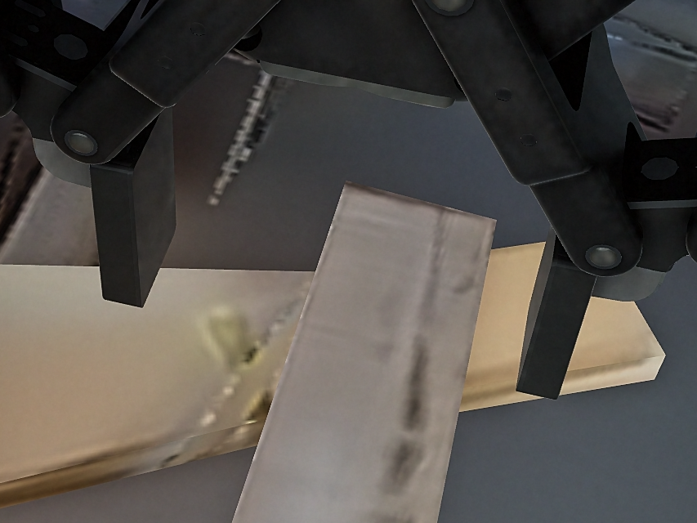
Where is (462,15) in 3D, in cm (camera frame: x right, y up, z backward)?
(1.6, 3.3, -17.6)

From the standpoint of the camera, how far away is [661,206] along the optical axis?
207 millimetres

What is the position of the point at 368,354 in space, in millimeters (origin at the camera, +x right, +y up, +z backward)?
(5, -25, -345)

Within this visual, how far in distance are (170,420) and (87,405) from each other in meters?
0.023

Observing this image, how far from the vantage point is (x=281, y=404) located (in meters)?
0.333

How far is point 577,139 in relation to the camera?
19.0 centimetres

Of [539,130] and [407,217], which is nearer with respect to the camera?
[539,130]

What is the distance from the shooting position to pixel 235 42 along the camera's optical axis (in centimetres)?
18.9

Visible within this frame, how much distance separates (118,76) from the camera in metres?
0.200

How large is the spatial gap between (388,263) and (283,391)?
2.08 inches

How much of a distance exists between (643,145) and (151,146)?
0.086 m

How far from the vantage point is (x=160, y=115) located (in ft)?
0.765

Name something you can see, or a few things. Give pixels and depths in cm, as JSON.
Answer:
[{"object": "grey weathered plank", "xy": [375, 320], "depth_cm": 35.2}]

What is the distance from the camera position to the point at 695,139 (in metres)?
0.213

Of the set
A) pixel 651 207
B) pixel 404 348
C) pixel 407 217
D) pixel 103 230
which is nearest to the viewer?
pixel 651 207

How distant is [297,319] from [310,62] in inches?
7.30

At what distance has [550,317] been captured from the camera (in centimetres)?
22.7

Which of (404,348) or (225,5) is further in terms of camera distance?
(404,348)
